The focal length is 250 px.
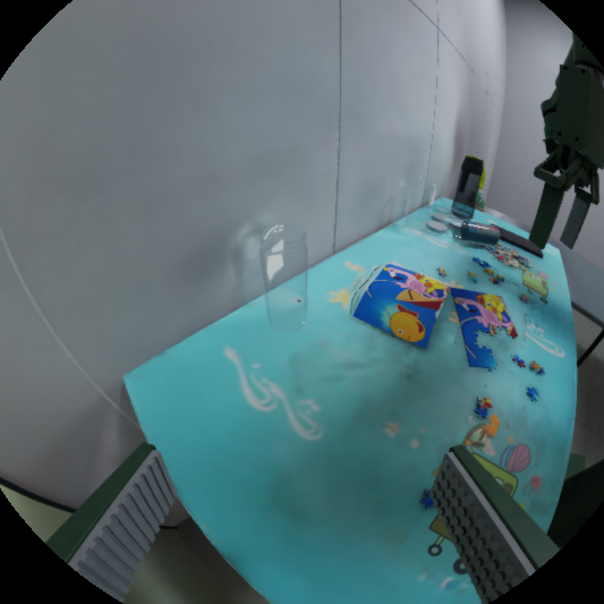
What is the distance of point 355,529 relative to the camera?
0.138 metres

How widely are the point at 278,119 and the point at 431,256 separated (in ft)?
1.159

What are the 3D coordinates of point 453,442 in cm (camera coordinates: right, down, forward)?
(14.1, 13.5, 18.4)

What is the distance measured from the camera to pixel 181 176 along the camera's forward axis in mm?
193

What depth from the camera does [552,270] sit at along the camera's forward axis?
0.397 metres

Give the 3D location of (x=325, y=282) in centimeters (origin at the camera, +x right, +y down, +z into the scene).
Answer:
(3.5, -2.8, 36.7)

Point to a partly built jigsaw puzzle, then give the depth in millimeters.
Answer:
(484, 313), 305 millimeters

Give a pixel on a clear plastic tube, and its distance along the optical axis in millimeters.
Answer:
[283, 291], 250 millimeters

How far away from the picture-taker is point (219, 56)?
0.142 m

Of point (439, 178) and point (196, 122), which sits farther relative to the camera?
point (439, 178)

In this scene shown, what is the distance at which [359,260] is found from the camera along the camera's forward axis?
1.355 ft

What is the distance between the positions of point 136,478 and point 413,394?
243mm

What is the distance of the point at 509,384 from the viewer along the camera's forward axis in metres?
0.218

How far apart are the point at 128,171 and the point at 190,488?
10.61 inches

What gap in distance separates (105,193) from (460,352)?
0.400 metres

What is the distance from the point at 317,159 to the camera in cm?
29.5

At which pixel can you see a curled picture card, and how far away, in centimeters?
(402, 314), 29.4 centimeters

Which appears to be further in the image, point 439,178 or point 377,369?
point 439,178

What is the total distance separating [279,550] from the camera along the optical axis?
0.414 ft
